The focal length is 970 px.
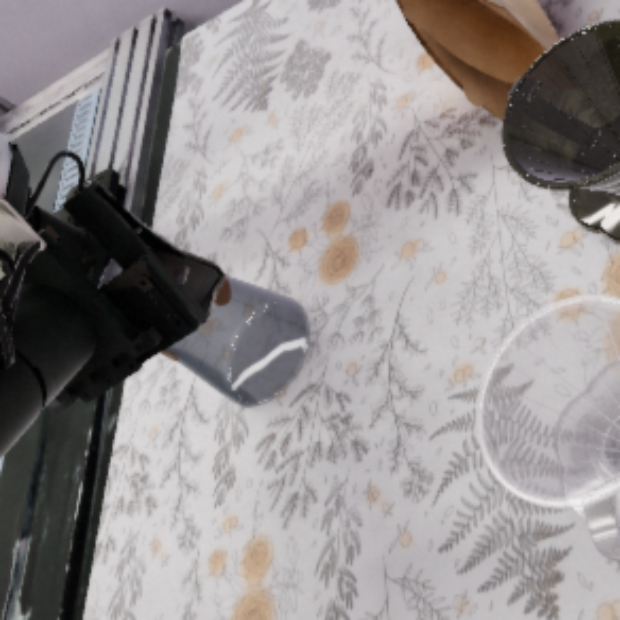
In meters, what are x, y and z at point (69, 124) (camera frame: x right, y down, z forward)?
(-0.264, -0.206, 1.126)

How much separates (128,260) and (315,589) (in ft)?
0.78

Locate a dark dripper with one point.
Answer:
(610, 122)

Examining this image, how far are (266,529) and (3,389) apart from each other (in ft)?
0.79

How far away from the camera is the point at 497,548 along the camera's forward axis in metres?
0.54

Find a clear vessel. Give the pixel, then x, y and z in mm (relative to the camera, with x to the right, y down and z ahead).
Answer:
(608, 387), at (156, 40, 495)

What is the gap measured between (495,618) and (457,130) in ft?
1.14

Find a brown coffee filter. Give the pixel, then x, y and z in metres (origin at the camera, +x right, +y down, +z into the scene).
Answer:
[502,43], at (0.134, -0.186, 0.671)

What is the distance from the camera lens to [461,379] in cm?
60.8

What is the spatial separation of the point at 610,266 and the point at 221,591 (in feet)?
1.12

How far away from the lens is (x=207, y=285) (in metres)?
0.62

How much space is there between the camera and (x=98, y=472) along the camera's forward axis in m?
0.84

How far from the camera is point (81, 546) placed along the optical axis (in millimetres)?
814

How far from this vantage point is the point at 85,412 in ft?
2.86

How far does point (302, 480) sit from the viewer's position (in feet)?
2.19

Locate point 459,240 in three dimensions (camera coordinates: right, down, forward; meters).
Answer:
(0.102, -0.047, 0.657)

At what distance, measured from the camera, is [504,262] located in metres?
0.62
